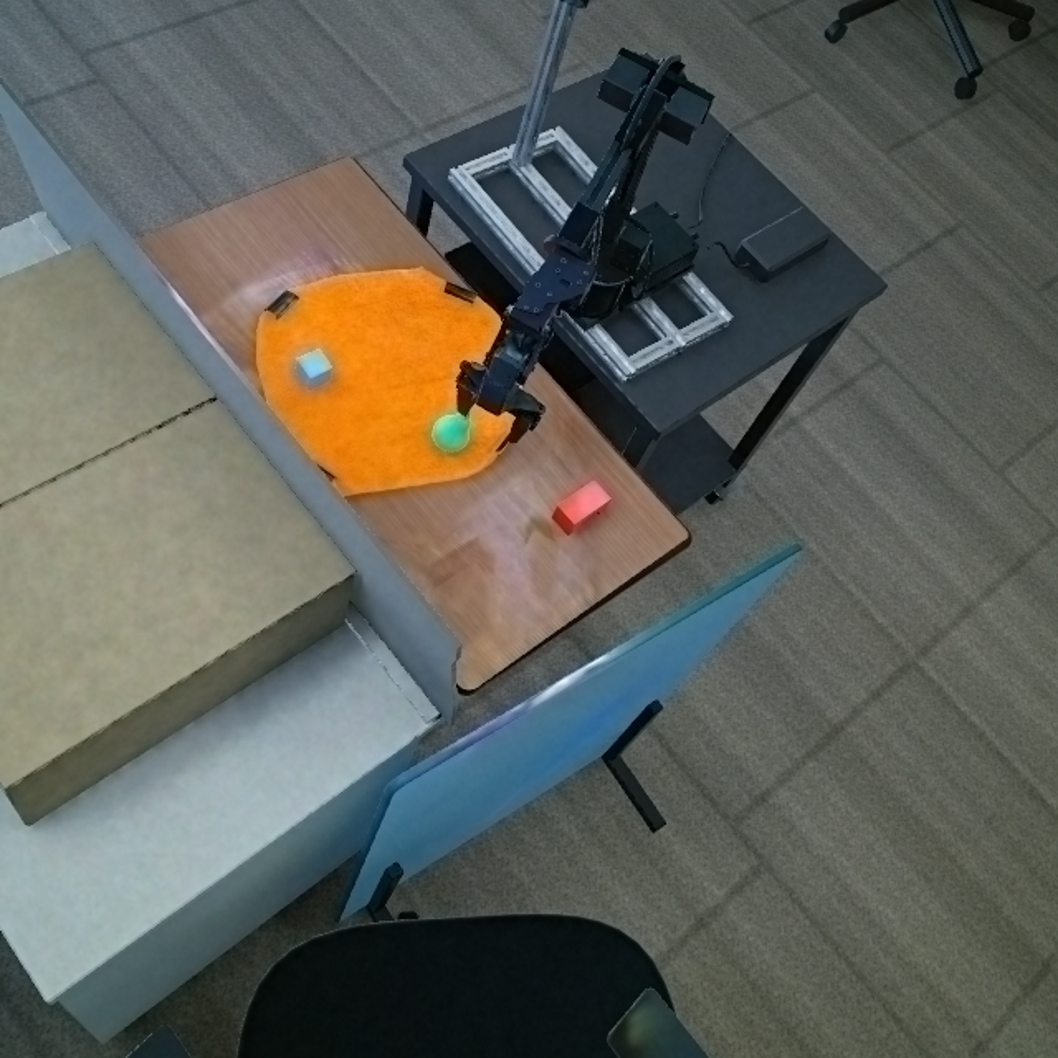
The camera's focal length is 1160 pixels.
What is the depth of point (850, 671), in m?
2.10
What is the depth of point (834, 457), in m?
2.33
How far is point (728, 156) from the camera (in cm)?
171.6
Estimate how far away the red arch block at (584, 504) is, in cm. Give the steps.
Actual size ~ 6.5 cm
Endpoints: (557, 524), (604, 491)
Size in pixels = sqrt((604 - 557)**2 + (524 - 491)**2) = 57 px
Distance = focal length * actual size / size in pixels = 1160 * 6.5 / 57 = 132.3 cm
